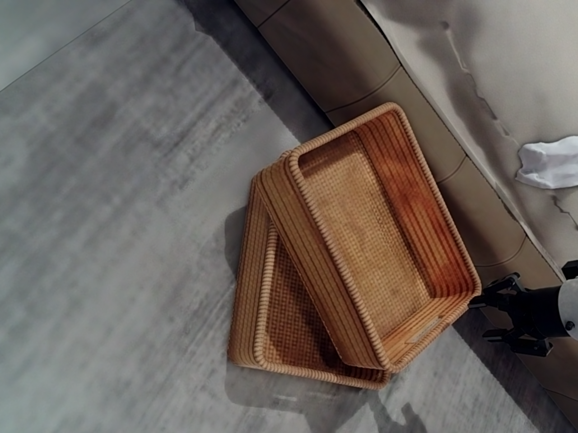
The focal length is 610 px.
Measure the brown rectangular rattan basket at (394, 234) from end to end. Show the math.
Physical span: about 39.8 cm
Edge pixels: (322, 134), (426, 347)
Span in the image = sqrt((426 - 322)^2 + (347 - 134)^2) = 237 px
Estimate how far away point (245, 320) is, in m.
1.055
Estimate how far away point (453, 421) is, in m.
1.378
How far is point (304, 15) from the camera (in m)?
1.100
